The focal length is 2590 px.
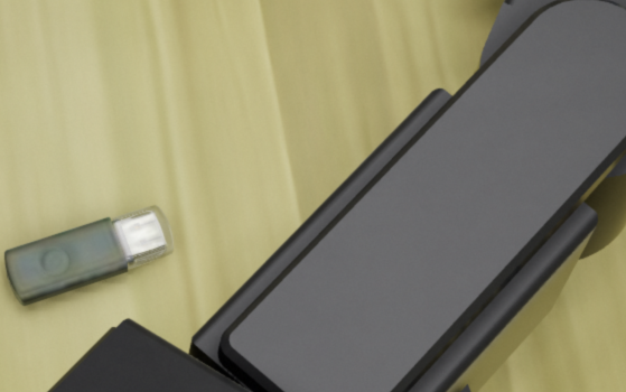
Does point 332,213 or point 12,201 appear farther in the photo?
point 12,201

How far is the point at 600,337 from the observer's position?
834 mm

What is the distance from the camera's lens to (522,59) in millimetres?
684

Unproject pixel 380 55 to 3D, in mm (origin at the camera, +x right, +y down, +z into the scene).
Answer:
(22, -47, 863)

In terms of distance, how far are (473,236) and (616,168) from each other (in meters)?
0.051

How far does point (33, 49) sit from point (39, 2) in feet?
0.057

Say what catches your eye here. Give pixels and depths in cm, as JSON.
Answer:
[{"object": "grey usb drive", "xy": [41, 260], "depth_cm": 82.0}, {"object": "clear cap", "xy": [140, 232], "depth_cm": 82.6}]

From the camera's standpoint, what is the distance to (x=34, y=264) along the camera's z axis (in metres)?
0.819

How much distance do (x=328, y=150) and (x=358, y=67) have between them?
3.2cm

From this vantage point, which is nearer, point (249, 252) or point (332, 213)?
point (332, 213)

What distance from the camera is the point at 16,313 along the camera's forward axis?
0.821 m

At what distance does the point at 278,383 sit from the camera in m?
0.637

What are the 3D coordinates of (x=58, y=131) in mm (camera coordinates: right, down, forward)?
(-83, -21, 844)

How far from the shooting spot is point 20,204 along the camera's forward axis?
2.738ft

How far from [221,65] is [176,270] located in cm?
7.3

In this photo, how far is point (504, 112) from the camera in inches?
26.63

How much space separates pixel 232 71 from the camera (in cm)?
85.7
